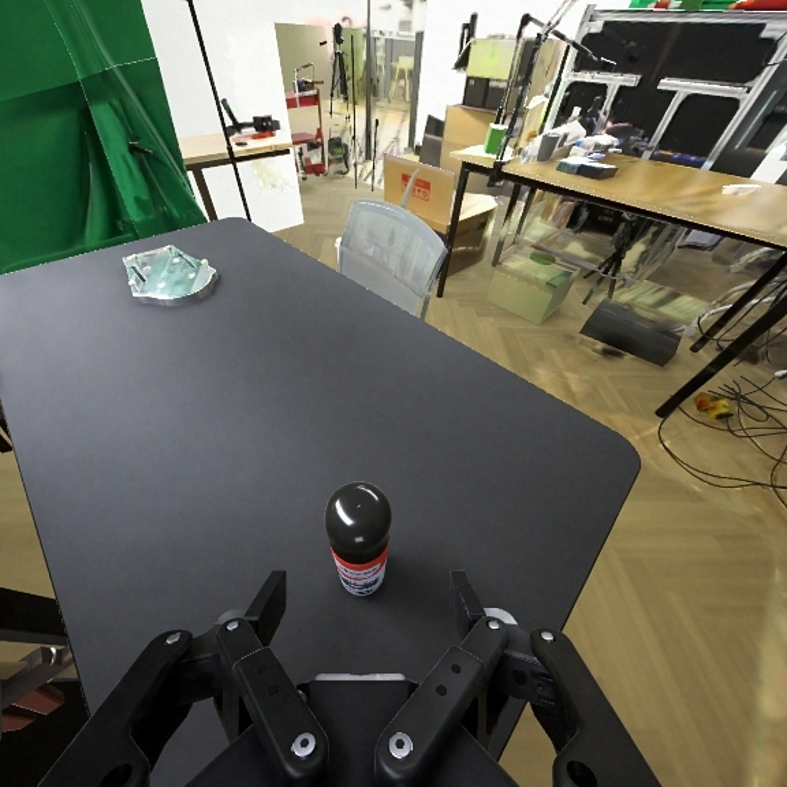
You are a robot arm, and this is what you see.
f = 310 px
(1) Pixel (514, 719) - right of the hand or not? (Y/N)
Solution: Y
(2) How far is pixel (340, 392) displaced vertically from the end effector's aim, in the end effector frame? Use a full sentence.
Solution: According to the wrist camera, pixel (340, 392) sits relative to the claw's center line at 11.1 cm up.
(3) Should the end effector go left or right so it's aligned with pixel (340, 392)? Use a full sentence.
Solution: Relative to the end effector, pixel (340, 392) falls on the left.
(4) In the end effector's frame, what displacement reaches pixel (291, 447)? Use a full sentence.
Solution: Your fingertips get to pixel (291, 447) if you move the hand 13.2 cm left, 2.7 cm up and 29.7 cm forward.
